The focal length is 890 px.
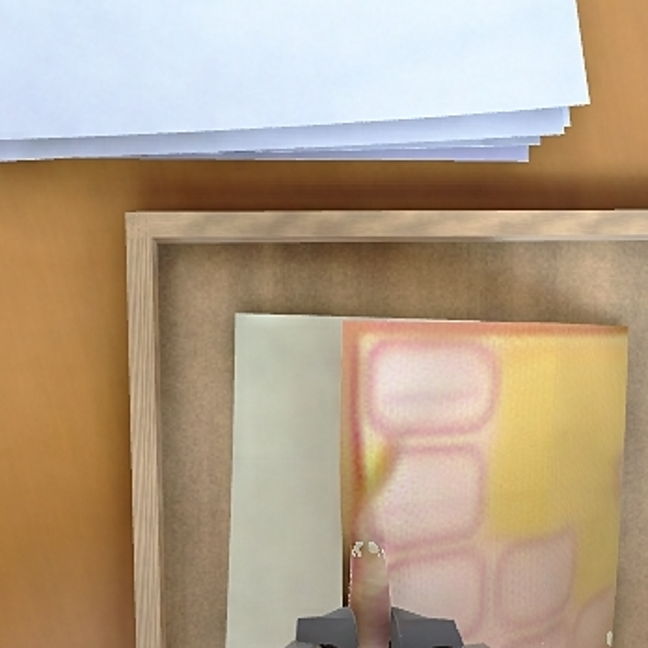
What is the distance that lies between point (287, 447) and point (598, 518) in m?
0.105

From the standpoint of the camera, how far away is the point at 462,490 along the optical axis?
240mm

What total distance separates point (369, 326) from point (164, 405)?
0.105 metres

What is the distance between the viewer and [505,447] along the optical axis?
0.809 ft

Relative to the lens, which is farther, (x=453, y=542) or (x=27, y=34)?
(x=27, y=34)

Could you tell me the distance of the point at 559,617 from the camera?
26.5cm

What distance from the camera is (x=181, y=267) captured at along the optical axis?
30.3 centimetres

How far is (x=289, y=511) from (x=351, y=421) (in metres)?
0.091

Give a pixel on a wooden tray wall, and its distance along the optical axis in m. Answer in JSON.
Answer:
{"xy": [149, 589], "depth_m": 0.284}

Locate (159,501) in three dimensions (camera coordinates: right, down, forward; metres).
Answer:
(-0.055, 0.059, 0.290)

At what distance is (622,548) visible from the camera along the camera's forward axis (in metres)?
0.314

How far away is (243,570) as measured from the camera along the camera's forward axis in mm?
302

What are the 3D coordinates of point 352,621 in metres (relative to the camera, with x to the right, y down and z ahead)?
(0.006, 0.063, 0.184)

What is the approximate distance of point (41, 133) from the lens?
0.928 ft

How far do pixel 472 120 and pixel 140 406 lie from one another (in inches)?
5.58

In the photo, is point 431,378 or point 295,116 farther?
point 295,116

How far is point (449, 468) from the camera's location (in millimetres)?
237

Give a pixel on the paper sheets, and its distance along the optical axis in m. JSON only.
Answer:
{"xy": [371, 153], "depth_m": 0.304}
